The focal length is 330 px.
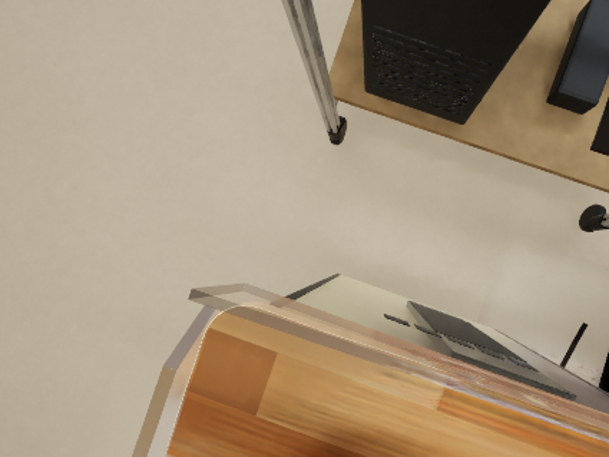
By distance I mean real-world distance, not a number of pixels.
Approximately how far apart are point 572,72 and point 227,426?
57.8 centimetres

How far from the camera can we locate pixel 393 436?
0.130 meters

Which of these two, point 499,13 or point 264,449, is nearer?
point 264,449

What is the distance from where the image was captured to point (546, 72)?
468 millimetres

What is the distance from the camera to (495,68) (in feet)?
1.120

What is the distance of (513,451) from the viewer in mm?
118

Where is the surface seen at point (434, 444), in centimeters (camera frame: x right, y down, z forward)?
(5.7, 9.5, 12.6)

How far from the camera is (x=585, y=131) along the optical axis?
1.467 feet

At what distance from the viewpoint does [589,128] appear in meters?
0.446

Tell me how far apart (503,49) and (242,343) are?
1.162ft

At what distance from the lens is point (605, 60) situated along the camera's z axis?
16.49 inches

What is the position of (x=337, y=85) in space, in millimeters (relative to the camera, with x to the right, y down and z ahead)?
(60, -212, 533)

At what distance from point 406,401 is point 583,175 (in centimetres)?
51.1

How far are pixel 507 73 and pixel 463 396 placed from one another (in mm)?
524

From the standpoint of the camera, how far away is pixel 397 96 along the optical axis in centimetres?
48.7

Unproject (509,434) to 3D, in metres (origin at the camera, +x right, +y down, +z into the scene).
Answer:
(0.089, 0.089, 0.120)

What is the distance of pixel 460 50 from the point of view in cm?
34.3

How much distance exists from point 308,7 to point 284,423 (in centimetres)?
36.0
